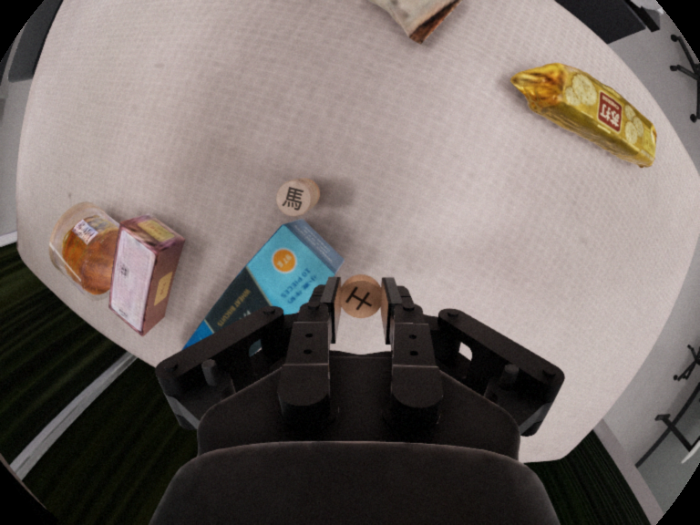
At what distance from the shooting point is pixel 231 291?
196mm

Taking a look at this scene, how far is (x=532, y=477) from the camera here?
0.025m

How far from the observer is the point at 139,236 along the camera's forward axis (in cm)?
19.0

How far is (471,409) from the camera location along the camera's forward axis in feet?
0.195

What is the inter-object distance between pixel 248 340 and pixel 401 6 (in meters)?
0.250

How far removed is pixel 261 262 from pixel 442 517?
187 mm

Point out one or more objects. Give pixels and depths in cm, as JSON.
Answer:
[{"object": "golden snack packet", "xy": [601, 120], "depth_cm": 14.3}, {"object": "pink-purple box", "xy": [143, 306], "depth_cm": 20.9}]

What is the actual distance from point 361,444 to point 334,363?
0.055 m

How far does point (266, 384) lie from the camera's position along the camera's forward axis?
0.071 metres

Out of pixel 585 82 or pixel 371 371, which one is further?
pixel 585 82

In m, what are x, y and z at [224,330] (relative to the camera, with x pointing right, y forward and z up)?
(-0.047, 0.095, -0.026)

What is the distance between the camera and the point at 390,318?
0.406 feet

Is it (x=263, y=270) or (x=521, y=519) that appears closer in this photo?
(x=521, y=519)

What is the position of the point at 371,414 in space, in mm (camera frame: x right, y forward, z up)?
(5, 61, -37)

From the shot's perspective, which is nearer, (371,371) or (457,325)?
(371,371)

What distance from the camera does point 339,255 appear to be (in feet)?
0.751

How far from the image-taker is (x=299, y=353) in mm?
76
